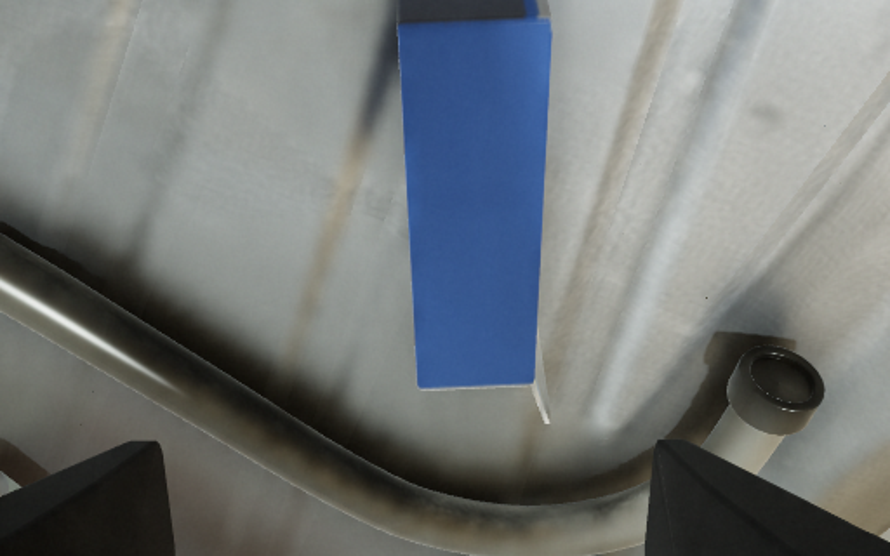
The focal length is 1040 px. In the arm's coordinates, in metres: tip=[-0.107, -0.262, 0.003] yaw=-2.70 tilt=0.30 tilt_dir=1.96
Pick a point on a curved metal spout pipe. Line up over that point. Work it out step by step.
Curved metal spout pipe: pixel (108, 343)
Going straight down, the gripper lands at: (425, 185)
Error right in the picture ≈ -0.063 m
Error up in the picture ≈ -0.062 m
Picture right, in the arm's axes = (cos(yaw), sin(yaw)) = (cos(-2.70), sin(-2.70)) = (-0.904, -0.427)
Picture up, in the arm's axes = (-sin(yaw), cos(yaw)) = (0.427, -0.904)
Move = error right × picture right + error up × picture up = -0.063 × (-0.904, -0.427) + (-0.062) × (0.427, -0.904) = (0.030, 0.083) m
Goal = tip + move = (-0.107, -0.262) + (0.030, 0.083) = (-0.077, -0.179) m
Distance to move = √(0.030² + 0.083²) = 0.088 m
Lined up to begin with (within 0.02 m)? 0.088 ≥ 0.02, so no
